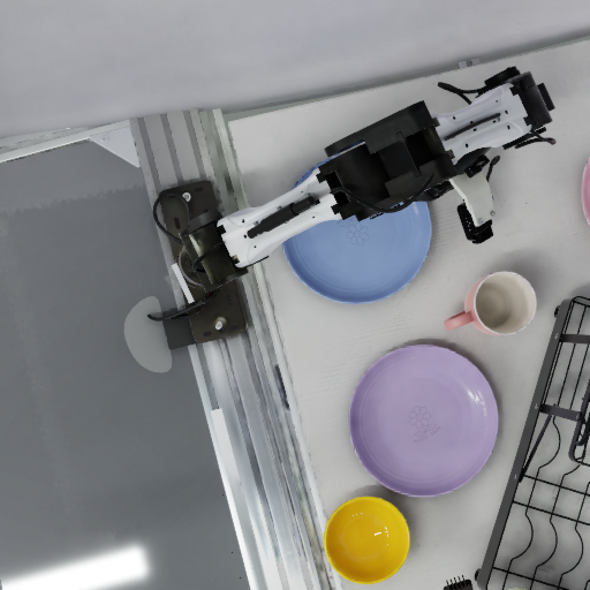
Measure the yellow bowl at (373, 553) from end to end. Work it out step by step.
Physical span ~ 11.1 cm
Edges: (367, 496), (367, 584)
Span in pixels = 584 - 496 = 88 px
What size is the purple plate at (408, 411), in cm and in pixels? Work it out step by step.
Physical span ~ 19.9 cm
Edges: (369, 474), (476, 367)
Span in pixels = sqrt((476 - 369)**2 + (474 - 367)**2) = 151 px
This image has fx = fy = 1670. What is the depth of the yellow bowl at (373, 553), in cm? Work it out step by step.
Depth = focal length * physical span / span in pixels = 1670 * 11.1 / 88 = 210.6 cm
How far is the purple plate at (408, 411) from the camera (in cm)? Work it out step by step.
Depth = focal length * physical span / span in pixels = 1670 * 19.9 / 151 = 220.1 cm
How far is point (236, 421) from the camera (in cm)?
216.8
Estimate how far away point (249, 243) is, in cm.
197.6
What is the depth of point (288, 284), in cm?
219.7
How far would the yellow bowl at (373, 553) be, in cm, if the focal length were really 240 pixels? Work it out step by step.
Depth = focal length * physical span / span in pixels = 240 * 11.1 / 88 = 30.3 cm
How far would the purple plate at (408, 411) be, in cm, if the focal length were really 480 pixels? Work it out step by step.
Depth = focal length * physical span / span in pixels = 480 * 19.9 / 151 = 63.3 cm
